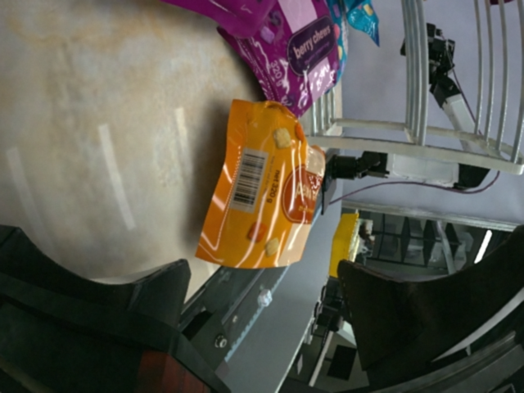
**Question:** How much does the wrist need to advance for the fingertips to be even with the orange candy bag at (277, 186)?
**Answer:** 6.1cm

**Question:** What's the range from the camera to point (153, 39)?
**Answer:** 11.3cm

**Question:** What forward advance puts the fingertips level with the blue candy bag at (366, 12)?
**Answer:** 30.7cm

**Question:** What is the forward (approach-axis) distance from the jaw tips to point (189, 228)?
**Answer:** 3.9cm

**Question:** How close are the fingertips to point (503, 124), distance-wise?
**Answer:** 42.5cm

**Question:** How far left or right of the fingertips is the orange candy bag at (277, 186)?
**Answer:** 1.1cm to the right

**Question:** Are the gripper and point (189, 228) aligned to within 3cm? Reply YES or NO.
**Answer:** NO

